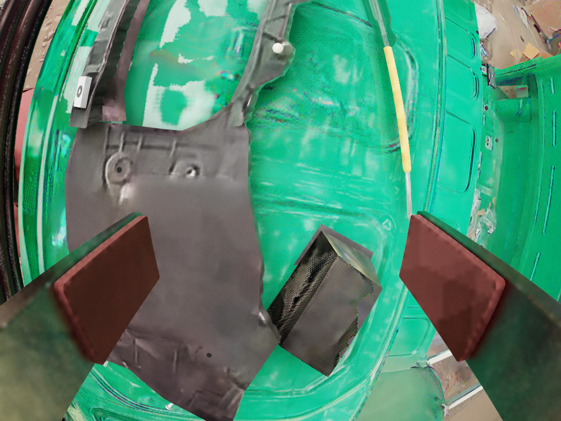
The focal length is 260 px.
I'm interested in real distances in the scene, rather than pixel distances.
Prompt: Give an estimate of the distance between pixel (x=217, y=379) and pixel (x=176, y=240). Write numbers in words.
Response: Nine centimetres

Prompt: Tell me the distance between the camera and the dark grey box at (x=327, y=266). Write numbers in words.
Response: Sixteen centimetres

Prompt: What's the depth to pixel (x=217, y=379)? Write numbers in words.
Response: Fourteen centimetres

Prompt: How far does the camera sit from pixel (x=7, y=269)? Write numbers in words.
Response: Thirteen centimetres

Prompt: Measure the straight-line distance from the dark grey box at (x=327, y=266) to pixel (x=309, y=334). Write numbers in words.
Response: Five centimetres

